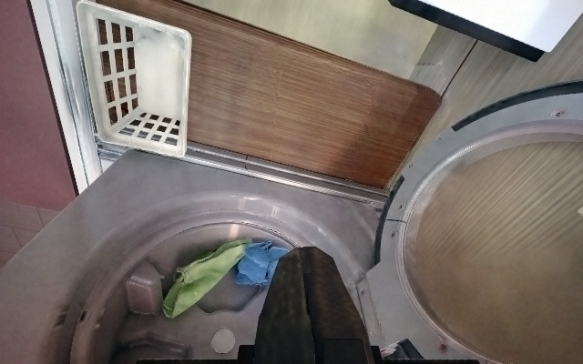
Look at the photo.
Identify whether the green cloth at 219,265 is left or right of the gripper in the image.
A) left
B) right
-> A)
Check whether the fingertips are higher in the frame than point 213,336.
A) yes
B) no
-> A)
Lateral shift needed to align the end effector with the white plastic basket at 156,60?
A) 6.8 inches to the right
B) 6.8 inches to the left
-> B)
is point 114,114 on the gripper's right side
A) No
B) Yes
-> A)
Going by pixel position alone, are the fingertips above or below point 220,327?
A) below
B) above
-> B)
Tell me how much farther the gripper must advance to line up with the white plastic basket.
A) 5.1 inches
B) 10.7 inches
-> B)
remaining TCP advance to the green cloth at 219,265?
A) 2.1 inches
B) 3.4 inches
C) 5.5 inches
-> C)
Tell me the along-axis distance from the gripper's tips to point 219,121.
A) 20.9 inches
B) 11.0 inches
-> B)
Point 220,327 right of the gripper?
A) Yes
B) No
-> B)
